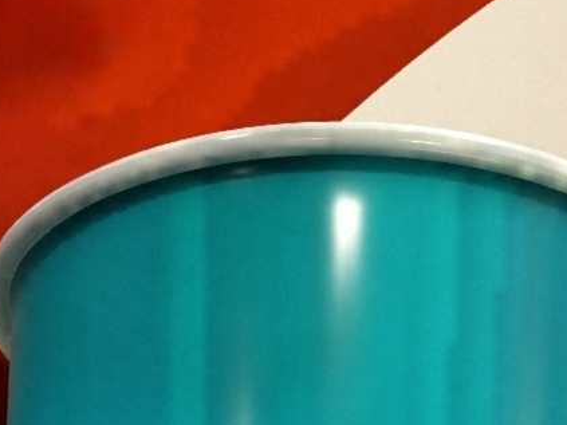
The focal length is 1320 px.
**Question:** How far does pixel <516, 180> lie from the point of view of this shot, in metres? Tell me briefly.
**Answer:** In camera coordinates, pixel <516, 180> has a depth of 0.143 metres.

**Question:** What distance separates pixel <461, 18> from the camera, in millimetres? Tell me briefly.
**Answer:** Pixel <461, 18> has a depth from the camera of 750 millimetres.

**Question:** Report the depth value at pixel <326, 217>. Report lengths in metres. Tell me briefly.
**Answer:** The depth of pixel <326, 217> is 0.138 metres.

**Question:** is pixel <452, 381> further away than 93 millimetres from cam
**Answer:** Yes.

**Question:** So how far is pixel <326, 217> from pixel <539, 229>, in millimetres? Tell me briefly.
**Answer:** distance from pixel <326, 217> to pixel <539, 229> is roughly 24 millimetres

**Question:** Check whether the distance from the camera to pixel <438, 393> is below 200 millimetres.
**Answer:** Yes.

